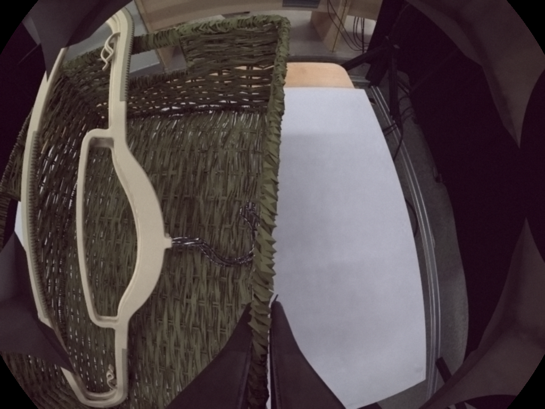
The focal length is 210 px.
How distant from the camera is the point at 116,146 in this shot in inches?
4.65

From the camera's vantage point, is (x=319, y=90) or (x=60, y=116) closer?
(x=60, y=116)

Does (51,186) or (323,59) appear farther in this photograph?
(323,59)

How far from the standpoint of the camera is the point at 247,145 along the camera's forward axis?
21.6 centimetres

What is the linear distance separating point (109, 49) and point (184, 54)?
0.221 ft

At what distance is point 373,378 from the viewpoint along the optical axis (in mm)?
198

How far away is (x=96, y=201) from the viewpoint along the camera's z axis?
0.629 feet

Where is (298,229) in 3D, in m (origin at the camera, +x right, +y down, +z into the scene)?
(0.031, 0.030, 0.254)

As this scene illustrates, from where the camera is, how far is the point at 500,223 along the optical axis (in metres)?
0.59

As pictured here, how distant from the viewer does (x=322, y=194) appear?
0.27 m

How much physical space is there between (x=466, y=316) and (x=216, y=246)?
1.50 metres

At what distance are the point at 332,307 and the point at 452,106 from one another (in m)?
1.21

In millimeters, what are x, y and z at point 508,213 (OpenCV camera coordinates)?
(1079, 40, 546)

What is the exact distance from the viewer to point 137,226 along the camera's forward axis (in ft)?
0.46

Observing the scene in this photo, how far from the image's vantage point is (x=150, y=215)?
0.14m

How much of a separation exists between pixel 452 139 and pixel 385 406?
4.806 ft

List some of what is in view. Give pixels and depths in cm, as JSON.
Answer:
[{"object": "beige clothes hanger", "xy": [151, 226], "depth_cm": 13.5}, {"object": "green woven basket", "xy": [158, 40], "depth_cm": 12.6}]

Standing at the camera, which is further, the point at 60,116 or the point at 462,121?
the point at 462,121
